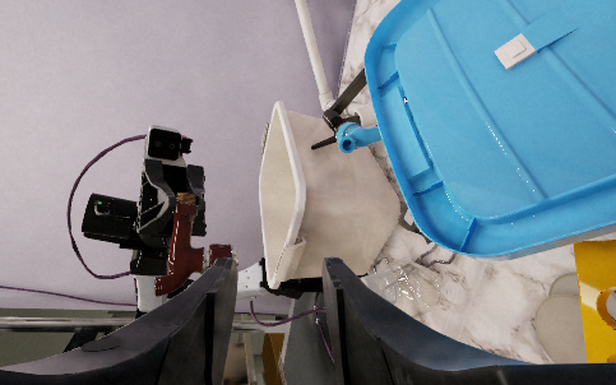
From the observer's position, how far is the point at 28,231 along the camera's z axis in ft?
2.619

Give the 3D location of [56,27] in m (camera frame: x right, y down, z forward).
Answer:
(-0.561, -0.367, 0.688)

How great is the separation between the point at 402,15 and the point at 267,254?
17.56 inches

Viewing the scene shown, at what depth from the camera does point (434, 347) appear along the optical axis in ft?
0.209

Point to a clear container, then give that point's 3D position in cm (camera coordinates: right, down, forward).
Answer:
(413, 302), at (12.5, 13.2, 37.6)

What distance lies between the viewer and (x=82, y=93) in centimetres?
73.6

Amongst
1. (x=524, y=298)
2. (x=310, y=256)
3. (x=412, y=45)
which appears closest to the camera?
(x=412, y=45)

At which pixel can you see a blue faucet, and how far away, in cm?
(355, 135), 40.4 cm

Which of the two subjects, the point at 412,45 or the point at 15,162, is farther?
the point at 15,162

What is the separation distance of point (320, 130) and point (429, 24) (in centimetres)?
35.3

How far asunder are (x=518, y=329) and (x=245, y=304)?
84.4 centimetres

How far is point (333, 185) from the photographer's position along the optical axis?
0.472 m

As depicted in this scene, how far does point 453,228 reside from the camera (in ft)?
0.652

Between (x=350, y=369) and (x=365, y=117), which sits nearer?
(x=350, y=369)

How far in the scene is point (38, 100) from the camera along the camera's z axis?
0.719 m

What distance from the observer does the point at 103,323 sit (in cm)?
92.4

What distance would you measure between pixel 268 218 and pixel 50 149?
0.579 meters

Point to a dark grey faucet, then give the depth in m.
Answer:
[333,123], 0.548 m

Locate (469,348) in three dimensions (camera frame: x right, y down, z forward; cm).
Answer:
(3.2, 3.1, 6.2)

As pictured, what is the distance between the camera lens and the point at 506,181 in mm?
180
